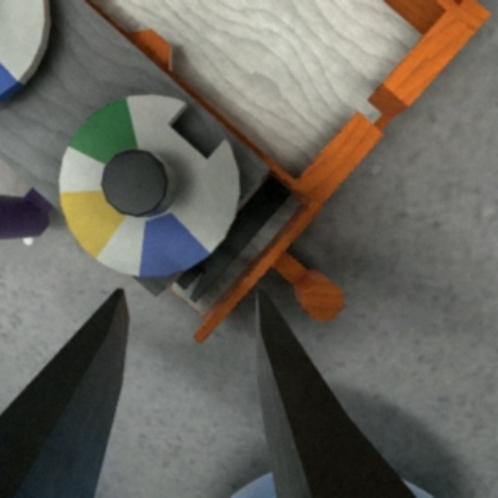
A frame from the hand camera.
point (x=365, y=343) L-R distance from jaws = Right 2.6in.
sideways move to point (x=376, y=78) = Right 2.6in.
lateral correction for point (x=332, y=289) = Right.
